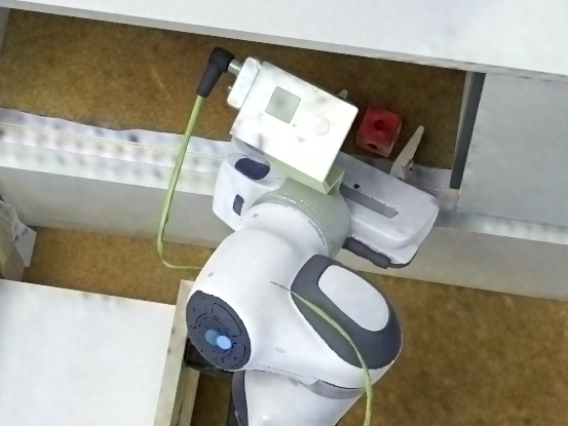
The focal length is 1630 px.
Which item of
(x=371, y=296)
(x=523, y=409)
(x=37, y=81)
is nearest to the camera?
(x=371, y=296)

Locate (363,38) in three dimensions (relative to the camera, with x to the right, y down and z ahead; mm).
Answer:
(60, -132, 1231)

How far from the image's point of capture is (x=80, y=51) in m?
1.650

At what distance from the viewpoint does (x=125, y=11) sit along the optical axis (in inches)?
48.94

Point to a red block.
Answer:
(386, 124)

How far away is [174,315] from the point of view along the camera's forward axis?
171.6 cm

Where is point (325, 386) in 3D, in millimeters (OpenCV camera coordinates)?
(35, 146, 1374)

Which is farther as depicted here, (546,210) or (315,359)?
(546,210)

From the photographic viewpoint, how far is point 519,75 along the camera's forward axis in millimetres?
1233

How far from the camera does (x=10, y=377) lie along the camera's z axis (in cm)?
170.1

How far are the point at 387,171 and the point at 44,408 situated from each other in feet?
1.422

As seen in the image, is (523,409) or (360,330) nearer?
(360,330)

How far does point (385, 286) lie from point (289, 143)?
1.530ft

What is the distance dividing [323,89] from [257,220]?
0.421 ft

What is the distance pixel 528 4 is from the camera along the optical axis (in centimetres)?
123.6

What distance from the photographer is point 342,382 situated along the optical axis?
53.88 inches

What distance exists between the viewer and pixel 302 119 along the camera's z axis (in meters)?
1.382

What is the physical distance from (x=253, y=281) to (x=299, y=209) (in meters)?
0.100
